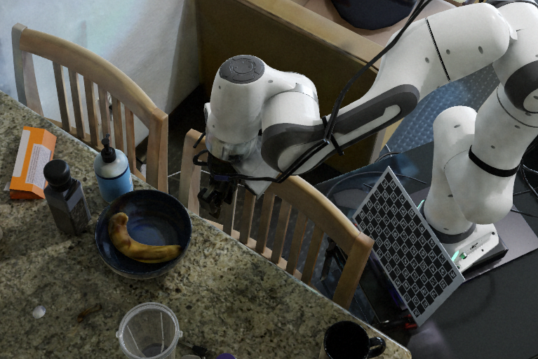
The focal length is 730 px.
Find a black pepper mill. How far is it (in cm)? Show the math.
Position in the image: (69, 205)
Edges: (48, 204), (83, 191)
Apparent span = √((83 - 48)² + (204 - 191)²) = 37 px
Actual span ≈ 7.0 cm
Distance = focal length × actual span / apparent span = 730 × 7.0 / 37 = 138.1 cm
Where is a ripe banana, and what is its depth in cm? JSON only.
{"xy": [153, 253], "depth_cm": 141.7}
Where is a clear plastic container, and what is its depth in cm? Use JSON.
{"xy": [158, 338], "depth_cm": 132.4}
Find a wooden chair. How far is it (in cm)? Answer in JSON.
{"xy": [29, 94], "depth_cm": 186.1}
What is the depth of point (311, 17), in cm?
230.7
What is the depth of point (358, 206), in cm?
182.5
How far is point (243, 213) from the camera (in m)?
1.68
